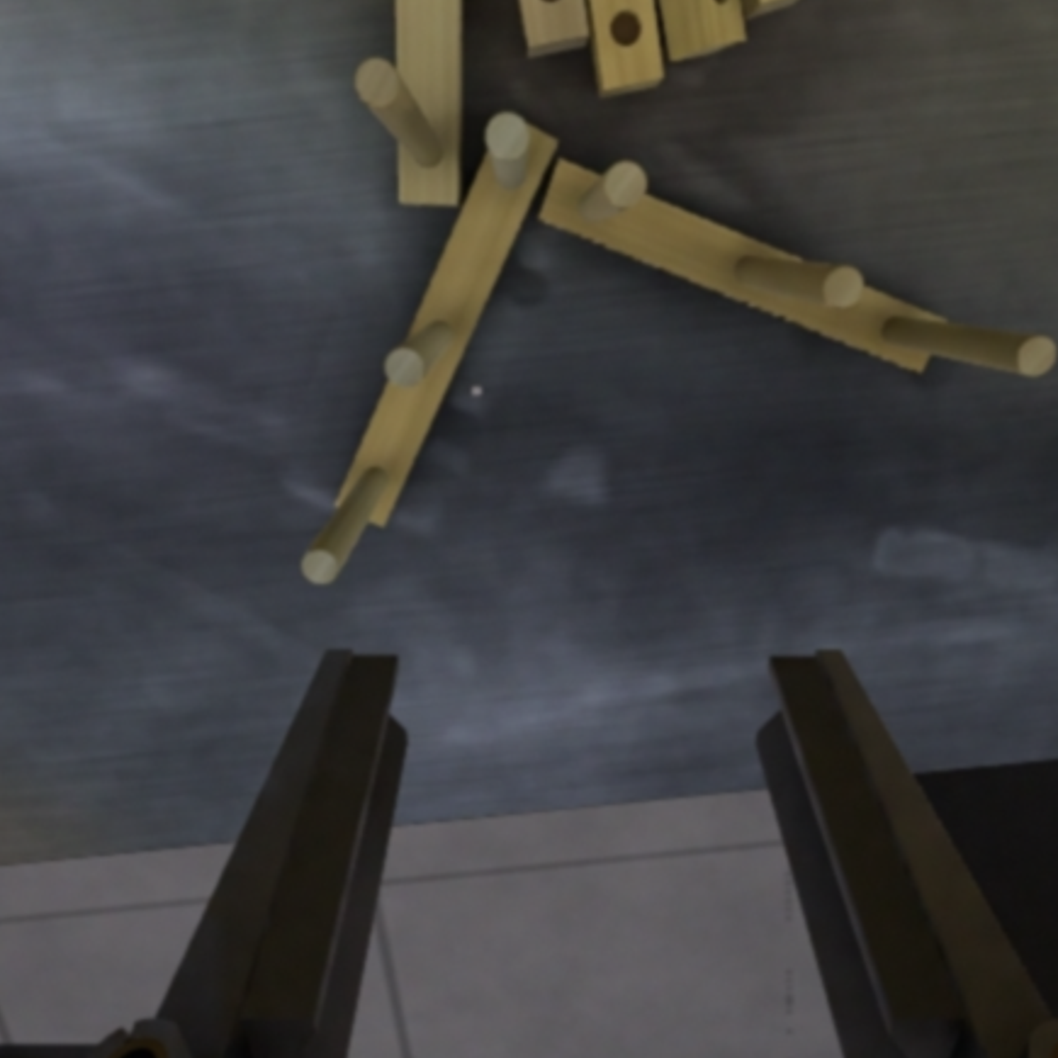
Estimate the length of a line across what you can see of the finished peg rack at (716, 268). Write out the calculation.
Real size ≈ 14.9 cm
Edges: (552, 177), (1037, 374)
Size in pixels = √((1037 - 552)² + (374 - 177)²) = 523 px
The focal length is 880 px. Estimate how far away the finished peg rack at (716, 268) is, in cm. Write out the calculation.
Depth = focal length × real size / size in pixels = 880 × 14.9 / 523 = 25.1 cm
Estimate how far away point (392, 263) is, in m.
0.29
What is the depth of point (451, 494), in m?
0.32
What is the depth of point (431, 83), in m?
0.26
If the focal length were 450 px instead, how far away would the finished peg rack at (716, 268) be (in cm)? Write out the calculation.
Depth = focal length × real size / size in pixels = 450 × 14.9 / 523 = 12.8 cm
